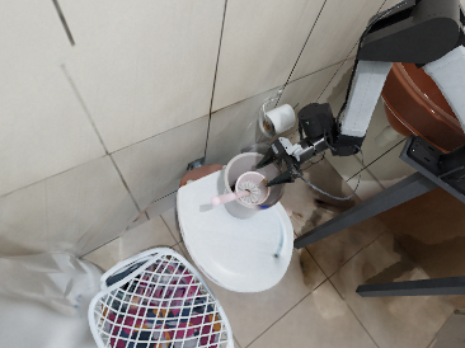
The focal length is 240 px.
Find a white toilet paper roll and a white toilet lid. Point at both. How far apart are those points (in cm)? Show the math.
White toilet paper roll: pixel (278, 114), depth ≈ 87.5 cm
White toilet lid: pixel (234, 264), depth ≈ 78.4 cm
Offset in the image plane ≈ 54.0 cm
Depth offset = 87.5 - 78.4 = 9.1 cm
Total distance = sqrt(offset in the image plane^2 + depth offset^2) = sqrt(54.0^2 + 9.1^2) = 54.8 cm
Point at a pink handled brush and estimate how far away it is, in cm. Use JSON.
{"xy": [245, 193], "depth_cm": 72.6}
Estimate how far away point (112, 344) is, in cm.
73.2
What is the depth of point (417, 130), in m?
0.682
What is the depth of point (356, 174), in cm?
144.1
